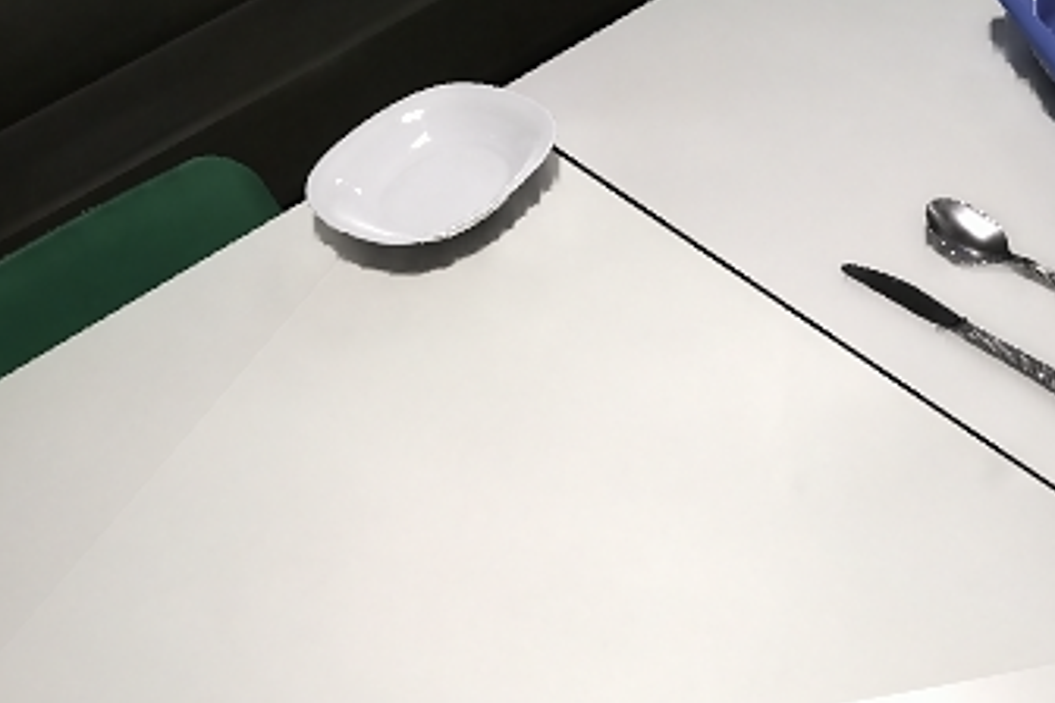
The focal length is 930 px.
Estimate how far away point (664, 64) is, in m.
0.883
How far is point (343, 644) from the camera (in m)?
0.561
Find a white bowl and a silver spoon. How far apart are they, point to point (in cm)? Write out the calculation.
White bowl: pixel (387, 161), depth: about 87.2 cm
Silver spoon: pixel (974, 243), depth: about 63.8 cm
Offset across the image: about 45.3 cm
Depth offset = 87.2 - 63.8 = 23.4 cm
Distance = sqrt(offset across the image^2 + depth offset^2) = sqrt(45.3^2 + 23.4^2) = 51.0 cm
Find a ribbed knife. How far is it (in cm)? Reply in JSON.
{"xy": [1022, 362], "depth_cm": 56.3}
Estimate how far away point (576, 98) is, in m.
0.883
